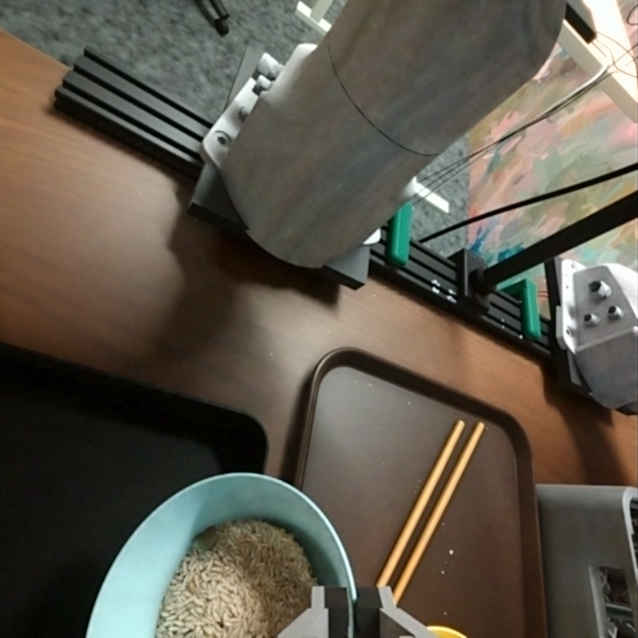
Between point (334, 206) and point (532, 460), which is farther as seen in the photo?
point (532, 460)

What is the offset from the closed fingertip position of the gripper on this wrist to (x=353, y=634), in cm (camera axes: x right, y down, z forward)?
(0.0, 0.1, -1.6)

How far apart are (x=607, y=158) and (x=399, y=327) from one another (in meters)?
1.51

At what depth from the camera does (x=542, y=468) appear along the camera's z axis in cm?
51.1

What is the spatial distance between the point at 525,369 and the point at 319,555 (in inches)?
17.35

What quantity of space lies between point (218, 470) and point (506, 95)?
12.02 inches

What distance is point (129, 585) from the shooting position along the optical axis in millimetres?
202

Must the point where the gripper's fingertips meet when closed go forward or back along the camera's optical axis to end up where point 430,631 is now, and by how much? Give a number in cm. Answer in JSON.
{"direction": "back", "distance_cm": 3.3}

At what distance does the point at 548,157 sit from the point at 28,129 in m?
1.93

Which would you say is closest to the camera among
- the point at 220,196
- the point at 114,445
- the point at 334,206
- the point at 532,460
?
the point at 114,445

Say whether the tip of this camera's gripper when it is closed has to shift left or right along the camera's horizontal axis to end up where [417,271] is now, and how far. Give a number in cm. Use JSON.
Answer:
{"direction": "right", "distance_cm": 9.8}

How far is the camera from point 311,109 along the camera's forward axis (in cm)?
27.2

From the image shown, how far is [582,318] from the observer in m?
0.58

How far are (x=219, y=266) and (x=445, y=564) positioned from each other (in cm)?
33.8

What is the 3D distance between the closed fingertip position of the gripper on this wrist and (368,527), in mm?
190

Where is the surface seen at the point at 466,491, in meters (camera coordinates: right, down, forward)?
(0.150, 0.175, 0.427)

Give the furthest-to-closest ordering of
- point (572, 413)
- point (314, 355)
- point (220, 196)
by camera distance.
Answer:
1. point (572, 413)
2. point (314, 355)
3. point (220, 196)

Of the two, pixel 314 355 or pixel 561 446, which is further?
pixel 561 446

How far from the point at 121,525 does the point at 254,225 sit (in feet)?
0.76

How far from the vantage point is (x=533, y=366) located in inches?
22.46

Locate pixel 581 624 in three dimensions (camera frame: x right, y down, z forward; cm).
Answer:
(24.6, 28.6, 39.3)

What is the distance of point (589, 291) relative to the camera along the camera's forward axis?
57.2 centimetres

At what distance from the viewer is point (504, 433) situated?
1.601 ft

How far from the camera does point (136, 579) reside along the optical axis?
0.21 metres

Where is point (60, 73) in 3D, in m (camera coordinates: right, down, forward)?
(-0.212, -0.202, 0.344)

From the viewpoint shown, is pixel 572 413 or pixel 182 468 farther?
pixel 572 413

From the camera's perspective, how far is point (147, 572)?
0.690 ft
